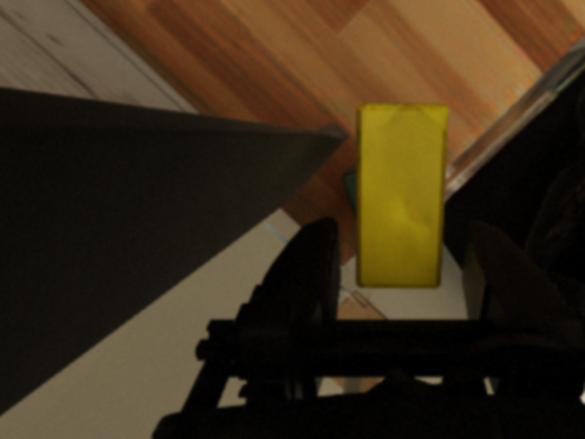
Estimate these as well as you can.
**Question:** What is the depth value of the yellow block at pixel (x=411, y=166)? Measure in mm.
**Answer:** approx. 110 mm

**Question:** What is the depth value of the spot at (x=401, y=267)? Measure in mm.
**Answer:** approx. 119 mm

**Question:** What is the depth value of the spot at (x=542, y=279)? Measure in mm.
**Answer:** approx. 86 mm

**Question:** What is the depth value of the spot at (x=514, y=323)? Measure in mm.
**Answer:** approx. 76 mm

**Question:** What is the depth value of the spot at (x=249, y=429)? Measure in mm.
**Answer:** approx. 78 mm

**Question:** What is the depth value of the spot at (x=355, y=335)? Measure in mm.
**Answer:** approx. 94 mm

